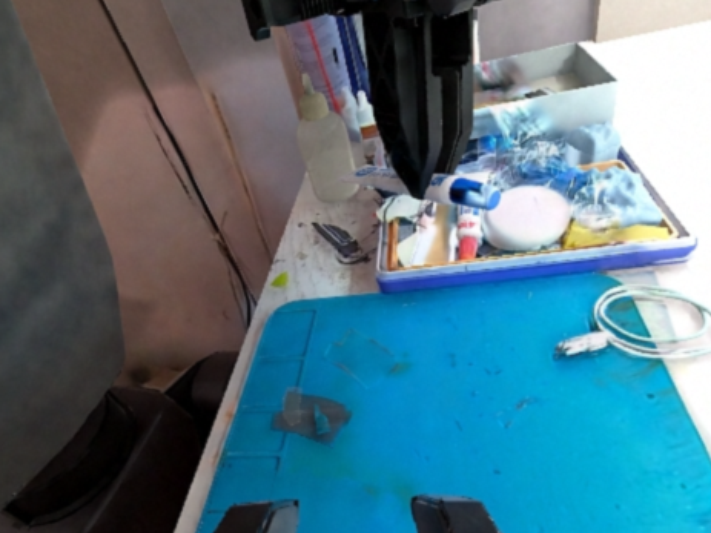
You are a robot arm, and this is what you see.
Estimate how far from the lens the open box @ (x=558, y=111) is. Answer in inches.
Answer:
12.2 inches
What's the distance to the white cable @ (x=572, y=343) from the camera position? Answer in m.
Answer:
0.210 meters
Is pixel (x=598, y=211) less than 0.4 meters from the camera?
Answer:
yes
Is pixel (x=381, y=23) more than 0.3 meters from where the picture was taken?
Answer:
no
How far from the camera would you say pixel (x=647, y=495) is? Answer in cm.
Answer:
15.9 centimeters
